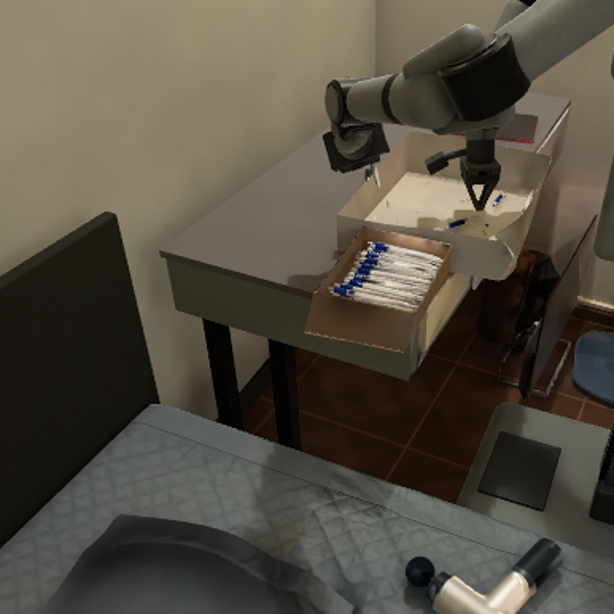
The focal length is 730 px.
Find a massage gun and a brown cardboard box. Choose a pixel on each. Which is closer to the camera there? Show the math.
Massage gun: at (477, 613), depth ≈ 101.3 cm
Brown cardboard box: at (398, 333), depth ≈ 113.8 cm
Comparison: 101.3 < 113.8
Answer: massage gun
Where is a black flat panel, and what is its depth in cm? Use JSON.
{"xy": [567, 283], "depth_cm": 202.6}
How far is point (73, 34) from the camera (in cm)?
115.4
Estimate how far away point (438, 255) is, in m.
1.313
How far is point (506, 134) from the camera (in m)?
1.839
